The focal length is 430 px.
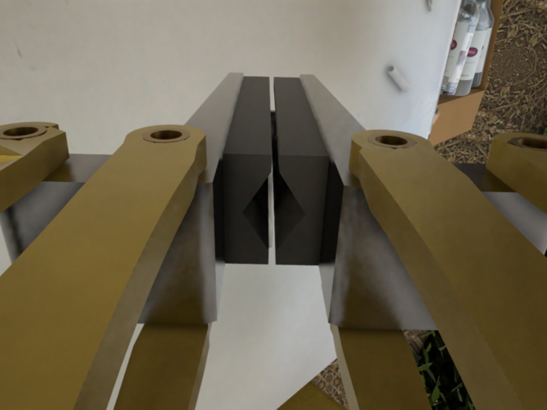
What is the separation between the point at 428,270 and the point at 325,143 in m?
0.041

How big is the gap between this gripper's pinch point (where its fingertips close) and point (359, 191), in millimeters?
80

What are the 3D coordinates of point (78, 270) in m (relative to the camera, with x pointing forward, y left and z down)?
(0.028, 0.013, 0.004)

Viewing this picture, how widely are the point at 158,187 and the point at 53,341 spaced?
2.0 cm

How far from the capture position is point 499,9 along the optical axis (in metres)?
1.261

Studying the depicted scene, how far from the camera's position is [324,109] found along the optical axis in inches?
3.48

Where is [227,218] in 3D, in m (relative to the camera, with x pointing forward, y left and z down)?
(0.070, 0.007, 0.002)

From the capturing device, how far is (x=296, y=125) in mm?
80

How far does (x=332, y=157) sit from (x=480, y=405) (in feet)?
0.143

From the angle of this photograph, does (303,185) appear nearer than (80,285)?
No

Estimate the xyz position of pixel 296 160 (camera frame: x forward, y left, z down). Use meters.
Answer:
(0.066, -0.004, -0.007)

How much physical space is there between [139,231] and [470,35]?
3.898ft

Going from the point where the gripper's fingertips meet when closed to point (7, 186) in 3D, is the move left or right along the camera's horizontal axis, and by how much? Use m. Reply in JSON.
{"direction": "left", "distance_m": 0.027}

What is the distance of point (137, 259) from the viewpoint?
0.029 metres

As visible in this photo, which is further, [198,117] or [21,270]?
[198,117]

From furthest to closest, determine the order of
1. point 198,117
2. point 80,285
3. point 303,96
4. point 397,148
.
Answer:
point 303,96, point 198,117, point 397,148, point 80,285

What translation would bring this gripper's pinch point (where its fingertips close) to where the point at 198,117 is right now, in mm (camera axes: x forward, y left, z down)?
(-48, 13, 11)

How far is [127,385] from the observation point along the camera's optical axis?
0.053 metres

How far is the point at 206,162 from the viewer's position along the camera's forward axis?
0.056 meters

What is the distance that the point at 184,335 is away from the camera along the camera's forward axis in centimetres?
6.0

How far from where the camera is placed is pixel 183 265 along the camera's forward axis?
0.057 m

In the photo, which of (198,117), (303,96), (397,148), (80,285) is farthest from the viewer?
(303,96)

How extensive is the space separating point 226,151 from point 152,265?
3.6 centimetres

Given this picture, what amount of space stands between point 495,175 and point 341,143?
0.022 meters

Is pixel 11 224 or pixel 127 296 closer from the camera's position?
pixel 127 296

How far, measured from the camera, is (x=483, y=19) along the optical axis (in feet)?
3.527
